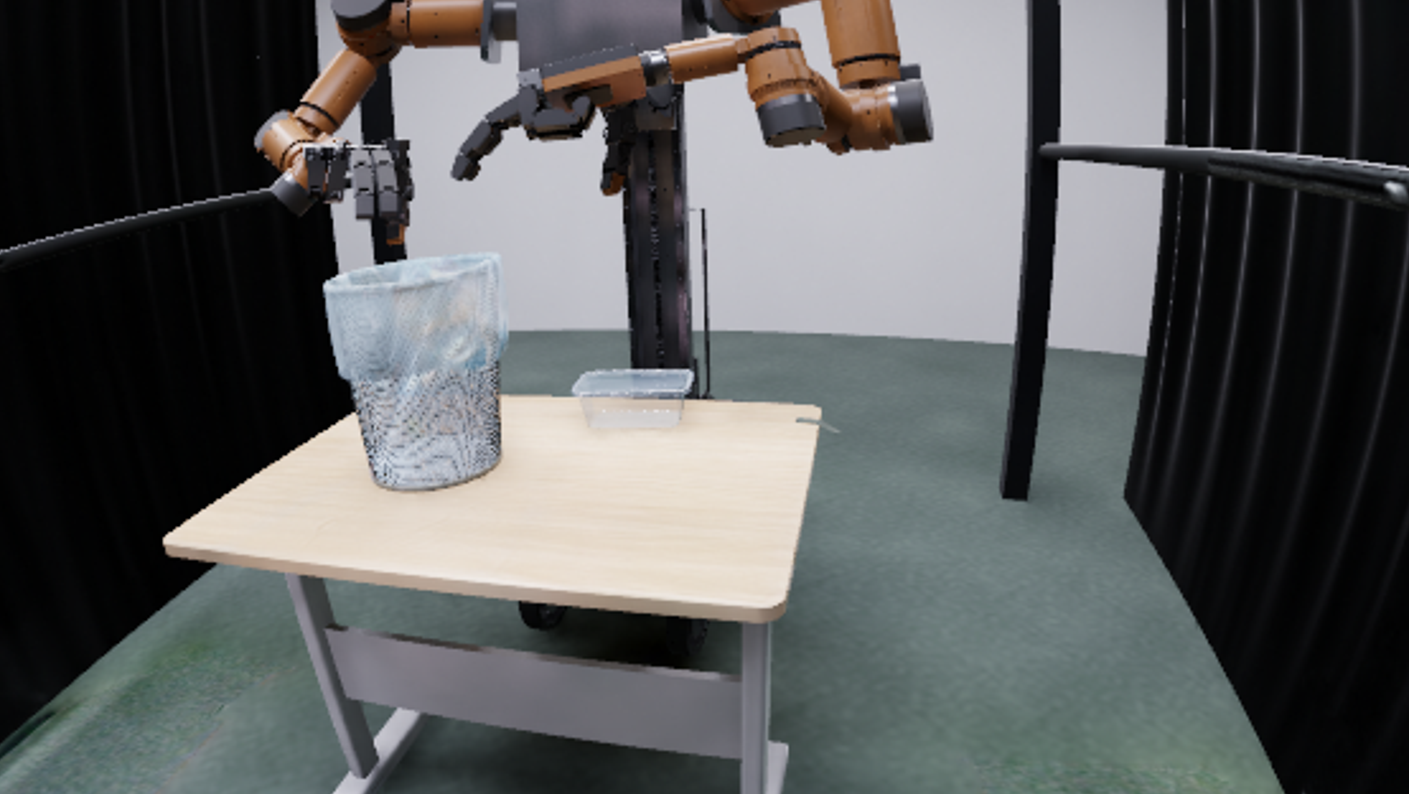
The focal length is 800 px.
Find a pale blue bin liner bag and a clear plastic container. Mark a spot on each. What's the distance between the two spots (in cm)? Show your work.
Pale blue bin liner bag: pixel (385, 311), depth ≈ 87.0 cm
Clear plastic container: pixel (652, 413), depth ≈ 116.1 cm
Offset across the image ≈ 31.3 cm
Depth offset = 116.1 - 87.0 = 29.1 cm
Distance = √(offset across the image² + depth offset²) = √(31.3² + 29.1²) = 42.7 cm
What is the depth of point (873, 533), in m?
2.17
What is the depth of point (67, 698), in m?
1.50
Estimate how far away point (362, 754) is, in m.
1.28
